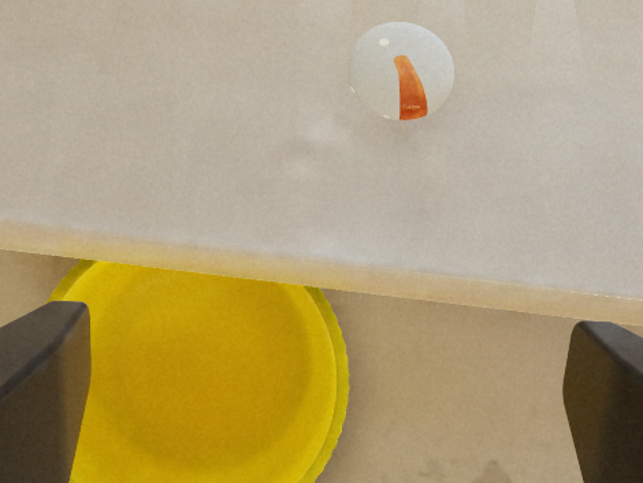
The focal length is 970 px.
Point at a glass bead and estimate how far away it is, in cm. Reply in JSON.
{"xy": [391, 78], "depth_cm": 15.7}
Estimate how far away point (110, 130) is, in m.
0.16
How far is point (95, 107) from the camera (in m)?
0.16
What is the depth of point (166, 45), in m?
0.17
